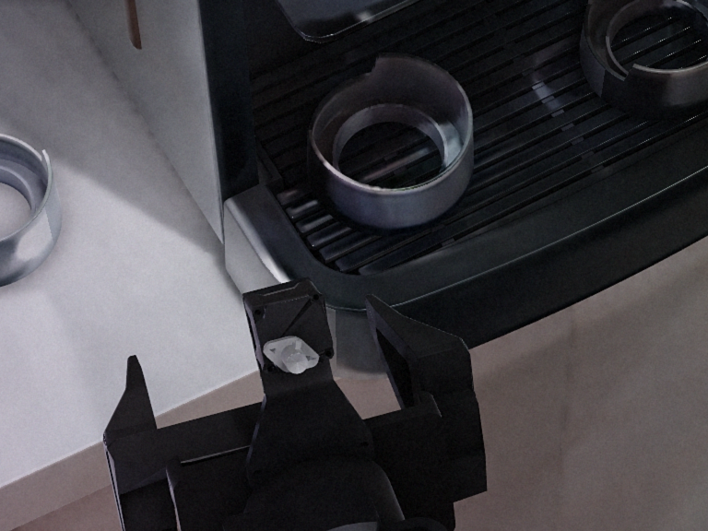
Of the drip tray grid near (336, 75) and the surface at (678, 464), the one with the larger depth is the surface at (678, 464).
Looking through the camera, the surface at (571, 214) is about 1.35m away.
Between the surface at (678, 464) and the drip tray grid near (336, 75), the distance is 0.46m.
